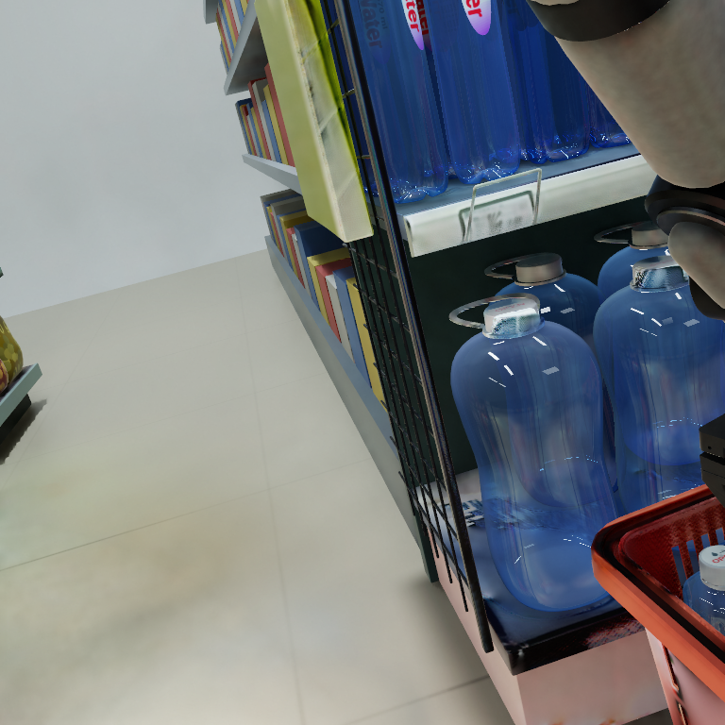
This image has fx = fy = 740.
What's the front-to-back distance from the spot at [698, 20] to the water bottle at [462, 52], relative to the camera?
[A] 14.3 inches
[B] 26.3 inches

A

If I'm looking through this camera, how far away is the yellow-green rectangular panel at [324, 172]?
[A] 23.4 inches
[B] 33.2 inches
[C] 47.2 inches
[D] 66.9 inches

A

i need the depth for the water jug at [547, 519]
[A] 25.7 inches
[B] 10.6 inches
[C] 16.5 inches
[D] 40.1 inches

A

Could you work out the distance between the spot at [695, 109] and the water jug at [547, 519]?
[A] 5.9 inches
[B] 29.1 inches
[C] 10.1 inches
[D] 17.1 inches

D

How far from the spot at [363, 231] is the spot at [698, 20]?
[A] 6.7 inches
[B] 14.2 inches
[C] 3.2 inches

B

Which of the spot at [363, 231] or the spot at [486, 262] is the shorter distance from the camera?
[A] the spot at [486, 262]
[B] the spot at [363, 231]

B

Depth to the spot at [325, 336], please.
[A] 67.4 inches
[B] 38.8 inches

A

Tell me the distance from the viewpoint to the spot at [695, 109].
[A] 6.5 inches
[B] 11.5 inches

B

